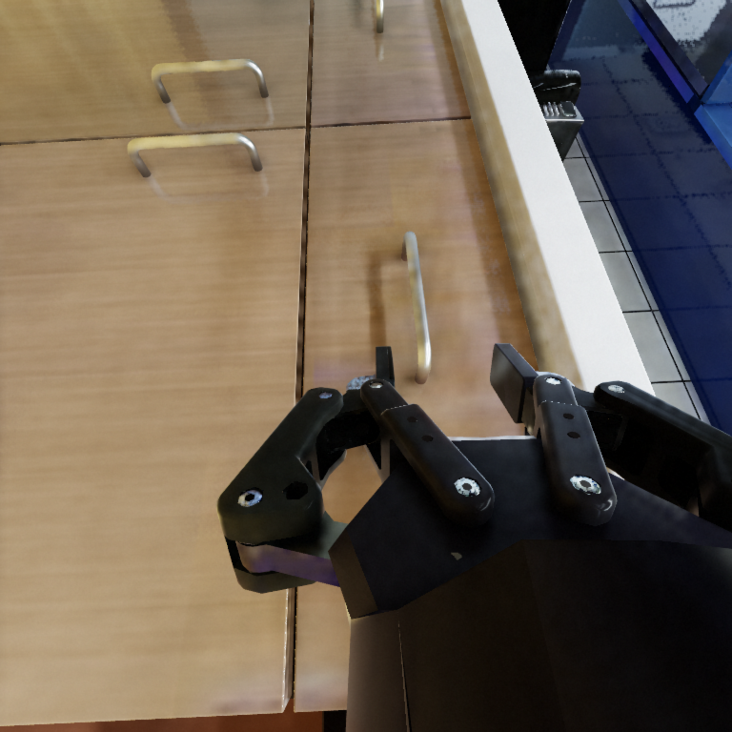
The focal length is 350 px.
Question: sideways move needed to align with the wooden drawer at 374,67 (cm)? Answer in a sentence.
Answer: The horizontal offset in the image from the tool tip to the wooden drawer at 374,67 is 3.3cm to the left.

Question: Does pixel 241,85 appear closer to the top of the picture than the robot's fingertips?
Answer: Yes.

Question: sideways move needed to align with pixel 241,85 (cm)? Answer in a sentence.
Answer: The horizontal offset in the image from the tool tip to pixel 241,85 is 17.3cm to the left.

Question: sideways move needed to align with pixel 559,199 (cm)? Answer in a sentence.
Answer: The horizontal offset in the image from the tool tip to pixel 559,199 is 10.0cm to the right.

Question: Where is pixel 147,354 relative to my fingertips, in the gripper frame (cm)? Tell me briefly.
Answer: It's 19.0cm to the left, 2.3cm down and 6.3cm forward.

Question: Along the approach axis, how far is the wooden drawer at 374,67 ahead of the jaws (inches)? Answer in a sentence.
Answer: The along-axis distance from the fingertips to the wooden drawer at 374,67 works out to 12.6in.

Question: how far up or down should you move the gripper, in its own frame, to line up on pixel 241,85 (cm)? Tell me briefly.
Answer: Move the gripper 18.3cm up.

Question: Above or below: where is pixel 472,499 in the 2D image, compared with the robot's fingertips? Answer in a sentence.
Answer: Pixel 472,499 appears below the robot's fingertips in the 2D image.

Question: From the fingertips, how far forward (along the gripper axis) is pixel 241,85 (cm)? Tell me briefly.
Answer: The approach-axis offset between the TCP and pixel 241,85 is 30.1cm.

